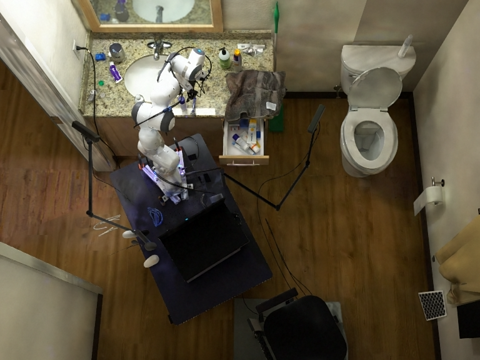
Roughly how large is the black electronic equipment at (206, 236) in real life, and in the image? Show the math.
True size ≈ 41.8 cm
Opposite edges: (171, 259), (235, 219)
Size in the image = √((235 - 171)² + (259 - 219)²) = 75 px
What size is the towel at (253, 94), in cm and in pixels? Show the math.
True size ≈ 35.2 cm
Opposite edges: (230, 97), (286, 91)
Size in the image = √((286 - 230)² + (97 - 91)²) = 56 px
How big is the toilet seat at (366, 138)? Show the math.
True size ≈ 34.4 cm
Opposite edges: (344, 138), (394, 138)
Size in the image = 394 - 344 = 50 px
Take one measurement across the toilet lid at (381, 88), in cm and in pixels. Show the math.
True size ≈ 34.9 cm
Opposite edges: (348, 88), (401, 88)
Size in the image = 401 - 348 = 53 px
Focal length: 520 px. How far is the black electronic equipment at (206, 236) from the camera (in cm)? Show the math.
Depth = focal length × true size / size in the image = 520 × 41.8 / 75 = 289.8 cm
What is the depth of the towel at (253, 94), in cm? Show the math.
Depth = focal length × true size / size in the image = 520 × 35.2 / 56 = 326.9 cm
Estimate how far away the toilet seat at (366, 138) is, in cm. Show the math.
Depth = focal length × true size / size in the image = 520 × 34.4 / 50 = 357.8 cm
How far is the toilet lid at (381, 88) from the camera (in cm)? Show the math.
Depth = focal length × true size / size in the image = 520 × 34.9 / 53 = 342.4 cm
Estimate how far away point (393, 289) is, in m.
3.63
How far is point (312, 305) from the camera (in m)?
3.14
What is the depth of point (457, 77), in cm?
314.1
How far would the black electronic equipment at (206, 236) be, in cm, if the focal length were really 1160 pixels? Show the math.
Depth = focal length × true size / size in the image = 1160 × 41.8 / 75 = 646.5 cm
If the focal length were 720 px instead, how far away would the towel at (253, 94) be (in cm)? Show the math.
Depth = focal length × true size / size in the image = 720 × 35.2 / 56 = 452.6 cm
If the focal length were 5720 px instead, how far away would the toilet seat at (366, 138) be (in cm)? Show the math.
Depth = focal length × true size / size in the image = 5720 × 34.4 / 50 = 3935.4 cm
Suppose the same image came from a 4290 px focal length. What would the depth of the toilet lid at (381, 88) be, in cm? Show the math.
Depth = focal length × true size / size in the image = 4290 × 34.9 / 53 = 2824.9 cm
